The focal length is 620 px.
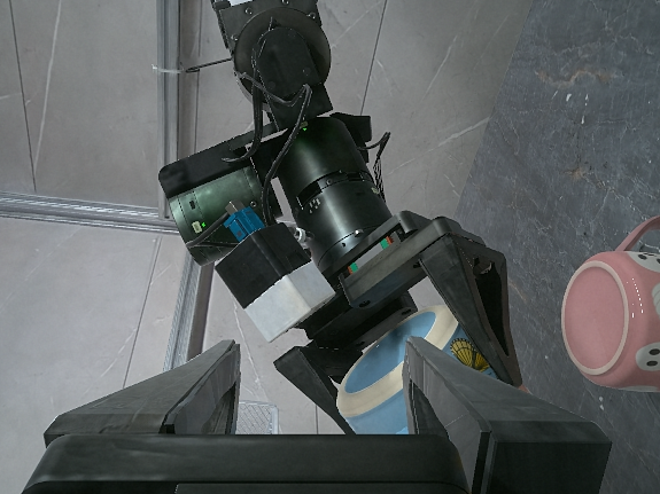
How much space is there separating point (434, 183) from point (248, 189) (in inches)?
28.02

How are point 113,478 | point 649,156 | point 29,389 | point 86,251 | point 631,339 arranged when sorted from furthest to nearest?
point 86,251
point 29,389
point 649,156
point 631,339
point 113,478

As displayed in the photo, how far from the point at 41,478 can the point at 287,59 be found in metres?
0.30

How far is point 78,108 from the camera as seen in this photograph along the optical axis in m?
0.93

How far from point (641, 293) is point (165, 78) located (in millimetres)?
719

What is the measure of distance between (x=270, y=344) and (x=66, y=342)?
0.28 m

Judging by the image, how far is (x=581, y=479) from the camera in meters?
0.11

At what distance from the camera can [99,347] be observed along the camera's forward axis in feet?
2.75

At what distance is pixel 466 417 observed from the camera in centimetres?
11.6

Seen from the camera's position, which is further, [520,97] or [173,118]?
[173,118]

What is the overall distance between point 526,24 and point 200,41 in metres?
0.45

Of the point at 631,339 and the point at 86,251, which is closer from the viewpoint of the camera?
the point at 631,339

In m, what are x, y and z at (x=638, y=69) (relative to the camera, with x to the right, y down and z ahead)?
(0.284, -0.164, 0.569)

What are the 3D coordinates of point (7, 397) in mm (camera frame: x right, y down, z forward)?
(-397, 185, 754)

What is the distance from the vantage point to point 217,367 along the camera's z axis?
14.6cm

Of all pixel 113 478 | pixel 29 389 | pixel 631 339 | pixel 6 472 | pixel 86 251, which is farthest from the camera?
pixel 86 251

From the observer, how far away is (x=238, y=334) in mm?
904

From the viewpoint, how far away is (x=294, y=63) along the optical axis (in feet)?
1.17

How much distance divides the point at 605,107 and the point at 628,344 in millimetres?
340

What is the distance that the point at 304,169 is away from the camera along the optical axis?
0.39m

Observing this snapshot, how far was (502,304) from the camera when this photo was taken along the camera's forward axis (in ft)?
1.10

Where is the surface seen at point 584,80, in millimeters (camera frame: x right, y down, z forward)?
(271, -177, 658)

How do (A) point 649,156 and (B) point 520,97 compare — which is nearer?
(A) point 649,156
